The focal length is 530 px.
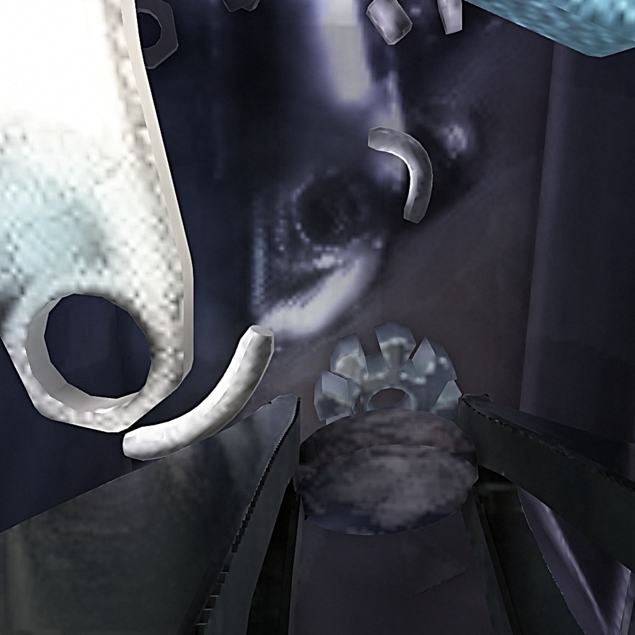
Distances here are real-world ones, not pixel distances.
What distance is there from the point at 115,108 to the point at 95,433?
0.075 metres

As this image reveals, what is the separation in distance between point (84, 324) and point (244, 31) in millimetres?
65

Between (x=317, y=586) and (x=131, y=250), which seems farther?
(x=317, y=586)

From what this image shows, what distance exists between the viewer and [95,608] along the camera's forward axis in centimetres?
2.6

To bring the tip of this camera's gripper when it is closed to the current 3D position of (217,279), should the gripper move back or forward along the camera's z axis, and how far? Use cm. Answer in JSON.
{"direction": "forward", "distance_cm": 2.1}

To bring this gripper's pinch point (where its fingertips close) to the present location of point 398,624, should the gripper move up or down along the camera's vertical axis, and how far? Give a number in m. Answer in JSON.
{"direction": "down", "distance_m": 0.032}

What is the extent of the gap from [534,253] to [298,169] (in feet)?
0.177

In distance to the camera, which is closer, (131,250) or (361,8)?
(131,250)

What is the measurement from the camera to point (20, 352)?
0.067 metres

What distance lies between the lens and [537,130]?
108mm

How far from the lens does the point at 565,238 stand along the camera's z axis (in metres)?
0.100

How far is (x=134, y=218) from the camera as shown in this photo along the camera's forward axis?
0.202ft

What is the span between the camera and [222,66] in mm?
105

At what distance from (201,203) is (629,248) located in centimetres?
8.0

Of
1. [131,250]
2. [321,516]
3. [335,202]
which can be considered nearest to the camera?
[131,250]

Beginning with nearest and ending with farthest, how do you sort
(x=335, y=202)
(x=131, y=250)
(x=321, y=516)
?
1. (x=131, y=250)
2. (x=321, y=516)
3. (x=335, y=202)

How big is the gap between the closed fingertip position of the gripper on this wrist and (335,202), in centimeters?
4.8

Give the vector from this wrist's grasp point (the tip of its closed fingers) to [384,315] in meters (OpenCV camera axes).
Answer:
(0.004, -0.021, 0.023)

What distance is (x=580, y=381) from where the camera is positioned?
3.76 inches

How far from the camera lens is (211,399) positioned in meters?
0.088

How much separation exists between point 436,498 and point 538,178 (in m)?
0.069

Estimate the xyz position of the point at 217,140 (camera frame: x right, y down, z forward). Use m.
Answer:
(-0.021, -0.036, 0.110)

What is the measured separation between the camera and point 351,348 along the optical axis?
0.367 ft

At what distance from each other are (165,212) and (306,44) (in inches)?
2.41

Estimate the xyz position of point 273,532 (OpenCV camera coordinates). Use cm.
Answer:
(-0.7, 3.3, 8.0)

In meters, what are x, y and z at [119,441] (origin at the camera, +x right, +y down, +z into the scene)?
(-0.046, 0.029, 0.124)

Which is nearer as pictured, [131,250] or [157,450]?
[131,250]
